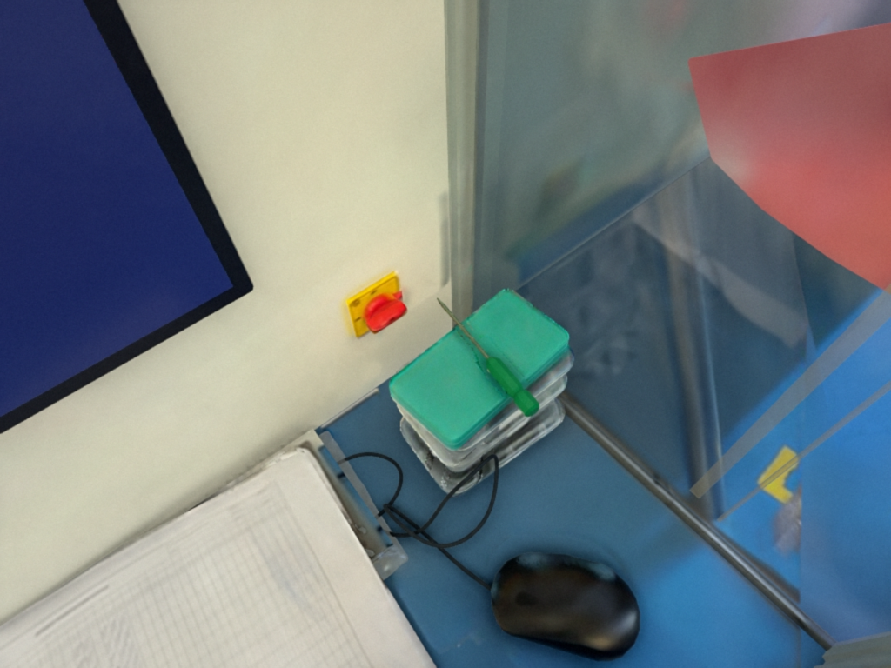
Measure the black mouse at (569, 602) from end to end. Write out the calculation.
Physical size ≈ 11.1 cm
Edges: (493, 580), (640, 624)
Size in pixels = √((640 - 493)² + (624 - 580)²) = 153 px
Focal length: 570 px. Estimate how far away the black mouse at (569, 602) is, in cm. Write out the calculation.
Distance from the camera = focal length × physical size / size in pixels = 570 × 11.1 / 153 = 41.4 cm
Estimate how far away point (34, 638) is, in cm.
41.8
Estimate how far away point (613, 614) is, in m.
0.413
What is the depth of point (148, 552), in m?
0.452
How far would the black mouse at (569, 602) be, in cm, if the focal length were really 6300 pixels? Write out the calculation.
Distance from the camera = focal length × physical size / size in pixels = 6300 × 11.1 / 153 = 457.1 cm
